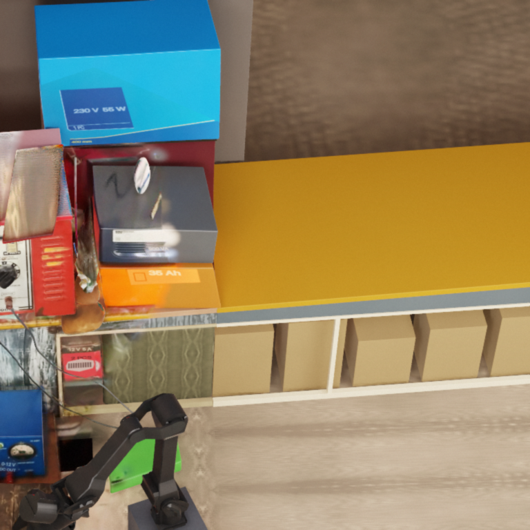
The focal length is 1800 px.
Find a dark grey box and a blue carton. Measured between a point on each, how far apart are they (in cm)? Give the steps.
Dark grey box: pixel (141, 223), depth ≈ 417.7 cm
Blue carton: pixel (111, 50), depth ≈ 409.6 cm
Difference in the image plane ≈ 39.8 cm
Depth difference = 417.7 - 409.6 = 8.1 cm
Total distance = sqrt(difference in the image plane^2 + depth difference^2) = sqrt(39.8^2 + 8.1^2) = 40.6 cm
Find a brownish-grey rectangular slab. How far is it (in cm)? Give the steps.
Pixel: (30, 194)
Edge pixels: (9, 191), (58, 197)
Span in pixels = sqrt((58 - 9)^2 + (197 - 191)^2) = 49 px
Real span ≈ 11.1 cm
Depth = focal length * real span / span in pixels = 1800 * 11.1 / 49 = 407.8 cm
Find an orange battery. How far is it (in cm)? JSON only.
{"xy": [173, 291], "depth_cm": 429.6}
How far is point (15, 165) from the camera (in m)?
4.092
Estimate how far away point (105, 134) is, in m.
4.250
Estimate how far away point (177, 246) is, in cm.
421.5
